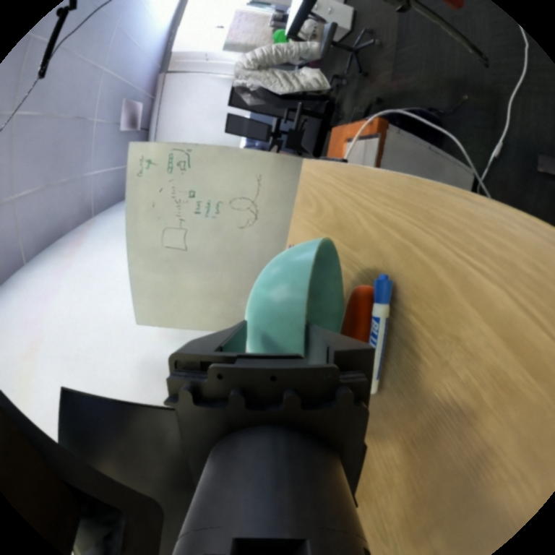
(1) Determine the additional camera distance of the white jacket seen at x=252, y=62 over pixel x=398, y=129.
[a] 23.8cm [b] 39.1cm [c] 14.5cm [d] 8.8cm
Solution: [b]
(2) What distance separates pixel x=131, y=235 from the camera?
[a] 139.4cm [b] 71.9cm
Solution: [b]
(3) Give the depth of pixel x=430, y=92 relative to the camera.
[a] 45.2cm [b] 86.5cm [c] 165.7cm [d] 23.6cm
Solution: [b]
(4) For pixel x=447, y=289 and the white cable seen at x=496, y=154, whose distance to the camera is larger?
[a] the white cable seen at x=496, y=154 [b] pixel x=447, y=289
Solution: [a]
